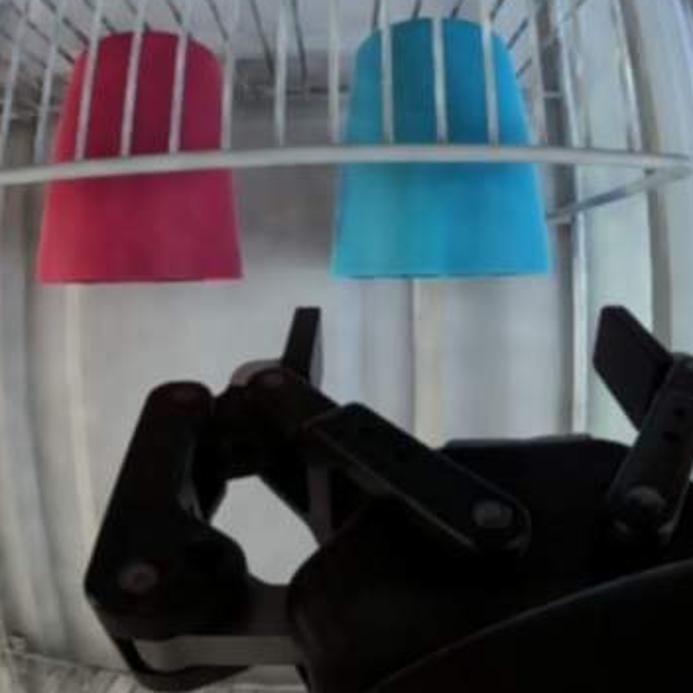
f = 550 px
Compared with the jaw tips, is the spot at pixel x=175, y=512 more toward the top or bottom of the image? bottom
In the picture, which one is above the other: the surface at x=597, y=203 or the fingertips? the surface at x=597, y=203
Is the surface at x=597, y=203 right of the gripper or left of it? right
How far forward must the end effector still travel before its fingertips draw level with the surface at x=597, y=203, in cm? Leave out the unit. 3.4
